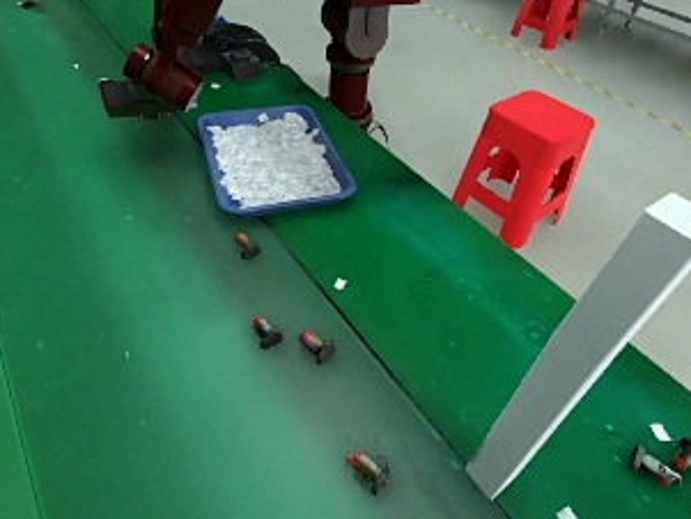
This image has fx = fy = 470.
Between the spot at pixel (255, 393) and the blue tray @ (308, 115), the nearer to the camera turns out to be the spot at pixel (255, 393).
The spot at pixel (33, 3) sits 142 centimetres from the camera.
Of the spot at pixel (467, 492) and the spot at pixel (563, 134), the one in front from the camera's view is the spot at pixel (467, 492).
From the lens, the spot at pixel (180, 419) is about 58 centimetres away.
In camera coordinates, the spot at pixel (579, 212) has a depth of 217 centimetres.
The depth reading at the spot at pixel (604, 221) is 214 centimetres.
